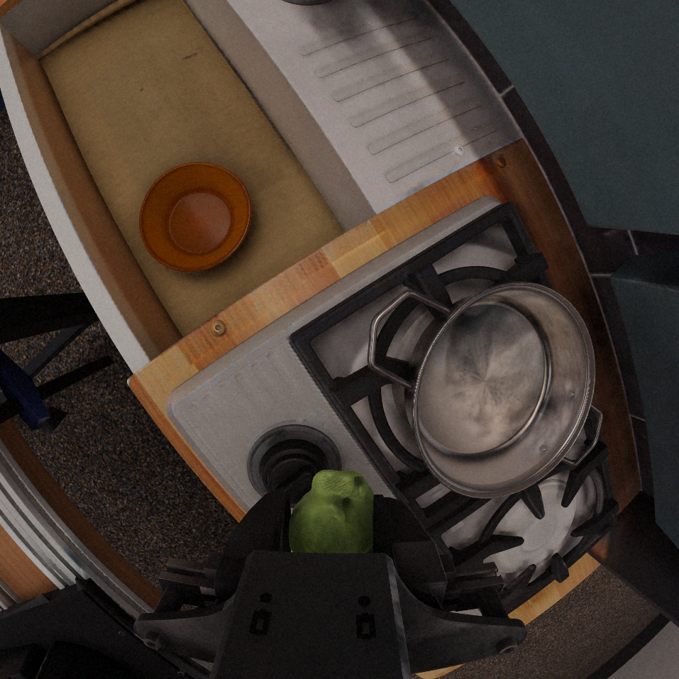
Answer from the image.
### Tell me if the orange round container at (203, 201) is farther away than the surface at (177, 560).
Yes.

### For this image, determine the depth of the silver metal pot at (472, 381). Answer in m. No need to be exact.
0.18 m.

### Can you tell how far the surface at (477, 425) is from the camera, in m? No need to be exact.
0.18 m.

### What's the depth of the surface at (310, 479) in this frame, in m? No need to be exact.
0.17 m.

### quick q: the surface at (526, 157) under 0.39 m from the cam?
Yes.

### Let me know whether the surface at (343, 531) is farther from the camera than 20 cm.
No.

